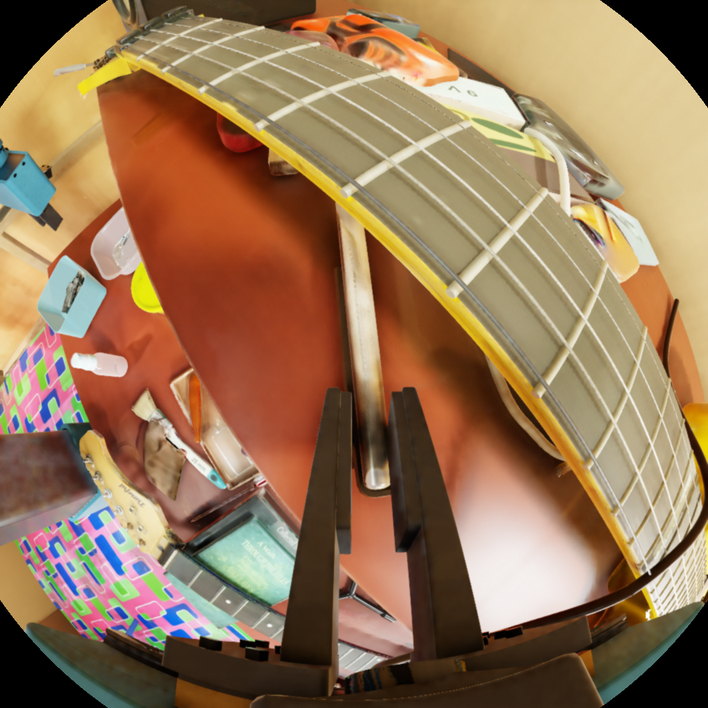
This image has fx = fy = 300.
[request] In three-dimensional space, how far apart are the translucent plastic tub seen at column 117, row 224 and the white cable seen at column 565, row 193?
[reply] 570 mm
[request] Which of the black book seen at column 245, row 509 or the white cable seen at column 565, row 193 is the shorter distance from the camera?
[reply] the white cable
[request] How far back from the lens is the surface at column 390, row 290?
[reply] 117 mm
